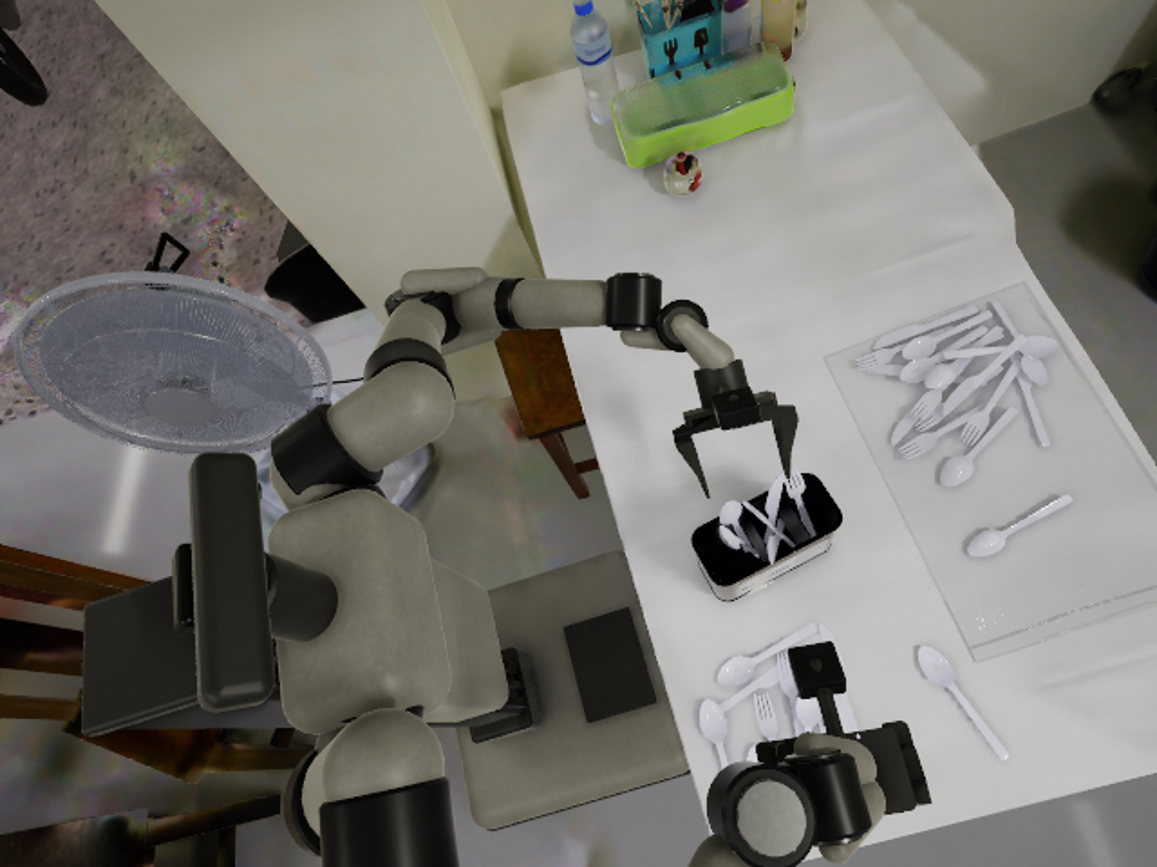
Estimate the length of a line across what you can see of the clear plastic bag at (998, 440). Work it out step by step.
True size ≈ 45.6 cm
Edges: (936, 314), (1091, 626)
Apparent size = sqrt((1091 - 936)^2 + (626 - 314)^2) = 348 px
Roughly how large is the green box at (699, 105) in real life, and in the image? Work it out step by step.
True size ≈ 30.6 cm
Edges: (616, 133), (791, 75)
Apparent size = sqrt((791 - 616)^2 + (133 - 75)^2) = 184 px
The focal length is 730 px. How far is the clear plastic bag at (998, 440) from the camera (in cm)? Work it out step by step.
Depth = focal length * true size / apparent size = 730 * 45.6 / 348 = 95.7 cm
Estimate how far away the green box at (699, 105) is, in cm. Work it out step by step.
Depth = focal length * true size / apparent size = 730 * 30.6 / 184 = 121.4 cm
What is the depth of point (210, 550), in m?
0.486
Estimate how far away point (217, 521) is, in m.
0.497
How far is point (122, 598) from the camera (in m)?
0.617
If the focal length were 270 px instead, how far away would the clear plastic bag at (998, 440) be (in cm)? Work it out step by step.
Depth = focal length * true size / apparent size = 270 * 45.6 / 348 = 35.4 cm
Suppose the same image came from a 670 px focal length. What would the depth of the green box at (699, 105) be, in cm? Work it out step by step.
Depth = focal length * true size / apparent size = 670 * 30.6 / 184 = 111.4 cm
